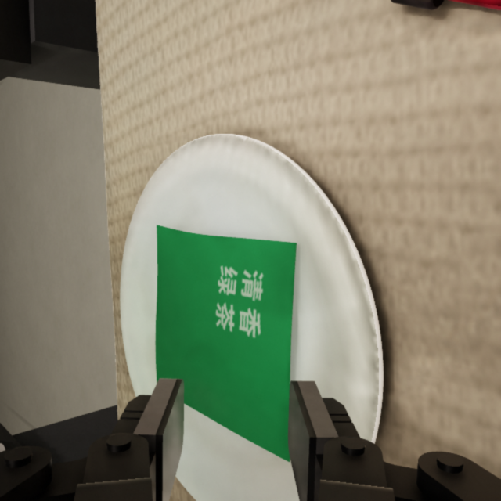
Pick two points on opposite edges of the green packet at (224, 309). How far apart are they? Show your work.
Physical size ≈ 8.4 cm
Edge pixels: (221, 425), (226, 236)
Size in pixels = √((226 - 221)² + (425 - 236)²) = 189 px
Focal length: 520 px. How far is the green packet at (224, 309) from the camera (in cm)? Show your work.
Depth = focal length · physical size / size in pixels = 520 · 8.4 / 189 = 23.1 cm
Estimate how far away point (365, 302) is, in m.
0.17
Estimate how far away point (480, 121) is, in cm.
14.3
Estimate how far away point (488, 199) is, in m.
0.14
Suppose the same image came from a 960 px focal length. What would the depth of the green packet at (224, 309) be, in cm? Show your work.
Depth = focal length · physical size / size in pixels = 960 · 8.4 / 189 = 42.7 cm
